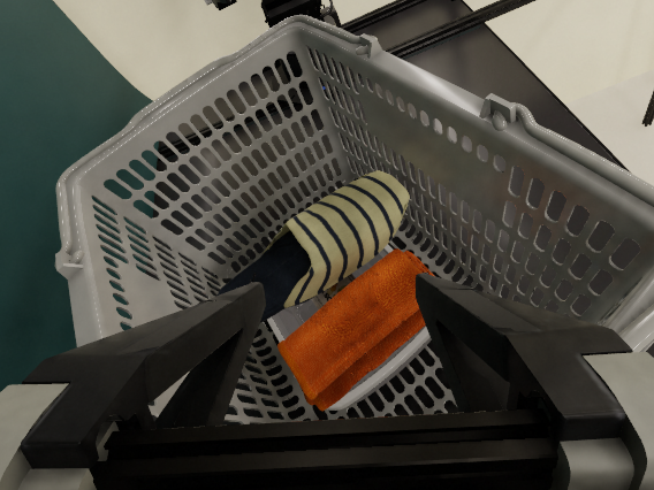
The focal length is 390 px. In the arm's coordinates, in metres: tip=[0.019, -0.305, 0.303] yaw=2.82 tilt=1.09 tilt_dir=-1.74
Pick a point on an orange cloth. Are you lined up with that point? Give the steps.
Orange cloth: at (341, 331)
Where the gripper would land if it went straight down: (441, 417)
Offset right in the picture ≈ -0.067 m
Offset up in the picture ≈ 0.062 m
Picture right, in the arm's axes = (cos(yaw), sin(yaw)) = (cos(2.82), sin(2.82)) = (-0.949, 0.316)
Picture up, in the arm's axes = (-sin(yaw), cos(yaw)) = (-0.316, -0.949)
Move = offset right × picture right + offset up × picture up = -0.067 × (-0.949, 0.316) + 0.062 × (-0.316, -0.949) = (0.044, -0.080) m
New position = tip + move = (0.019, -0.305) + (0.044, -0.080) = (0.063, -0.385) m
Distance to move = √(0.044² + (-0.080)²) = 0.091 m
Lined up (within 0.02 m)? 0.091 ≥ 0.02, so no
